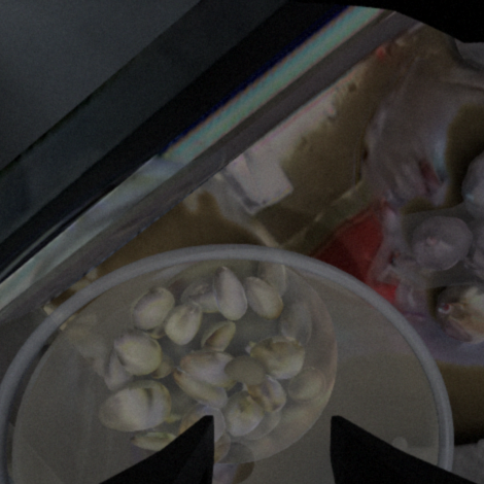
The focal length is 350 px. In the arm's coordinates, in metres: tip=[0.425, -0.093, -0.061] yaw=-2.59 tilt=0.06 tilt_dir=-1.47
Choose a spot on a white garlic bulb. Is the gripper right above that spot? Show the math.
White garlic bulb: at (460, 306)
Where the gripper would land: (267, 402)
Gap right in the picture ~ 0.130 m
Gap up in the picture ~ 0.011 m
Picture right, in the arm's axes = (cos(yaw), sin(yaw)) = (cos(-2.59), sin(-2.59)) = (-0.852, -0.524)
Picture up, in the arm's axes = (-sin(yaw), cos(yaw)) = (0.524, -0.852)
Move = gap right * picture right + gap up * picture up = 0.130 * (-0.852, -0.524) + 0.011 * (0.524, -0.852) = (-0.105, -0.077) m
Target = tip + move = (0.425, -0.093) + (-0.105, -0.077) = (0.320, -0.170) m
Length of the move = sqrt((-0.105)**2 + (-0.077)**2) = 0.130 m
Lined up (within 0.02 m)? 0.130 >= 0.02, so no
